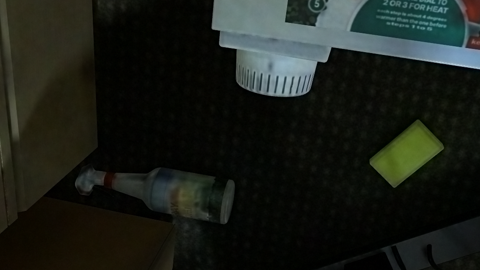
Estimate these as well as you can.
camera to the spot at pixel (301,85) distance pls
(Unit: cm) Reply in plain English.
Measured from the camera, the spot at pixel (301,85) is 43.3 cm away.
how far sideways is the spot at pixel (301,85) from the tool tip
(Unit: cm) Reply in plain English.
Centering the tool tip on the spot at pixel (301,85) calls for a sideways translation of 4.3 cm right.
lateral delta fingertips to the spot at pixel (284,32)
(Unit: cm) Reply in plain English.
The TCP must translate sideways to align with the spot at pixel (284,32), by 2.8 cm right.
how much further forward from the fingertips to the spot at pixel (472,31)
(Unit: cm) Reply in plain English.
Projected onto the approach axis, the distance from the fingertips to the spot at pixel (472,31) comes to 28.1 cm.
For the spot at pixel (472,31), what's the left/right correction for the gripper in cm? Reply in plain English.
The sideways correction needed to align the end effector with the spot at pixel (472,31) is 14.8 cm right.
